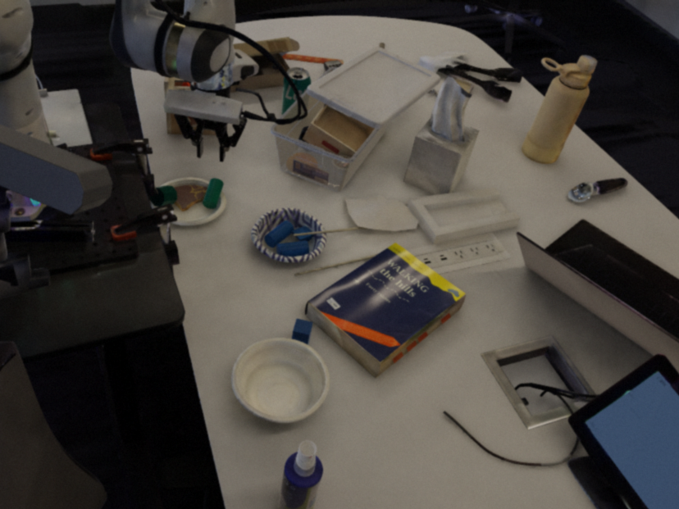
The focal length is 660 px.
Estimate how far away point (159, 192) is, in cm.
132.7
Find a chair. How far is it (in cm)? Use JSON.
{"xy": [29, 463], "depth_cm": 88.1}
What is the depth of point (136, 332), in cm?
97.3
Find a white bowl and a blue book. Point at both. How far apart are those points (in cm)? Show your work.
White bowl: at (275, 395), depth: about 108.0 cm
Blue book: at (358, 314), depth: about 116.7 cm
Offset in the image plane: about 19.0 cm
Depth offset = 116.7 - 108.0 = 8.7 cm
Straight-line distance = sqrt(offset in the image plane^2 + depth offset^2) = sqrt(19.0^2 + 8.7^2) = 20.9 cm
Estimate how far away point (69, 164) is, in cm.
42.7
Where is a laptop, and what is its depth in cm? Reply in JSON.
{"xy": [610, 266], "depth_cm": 137.2}
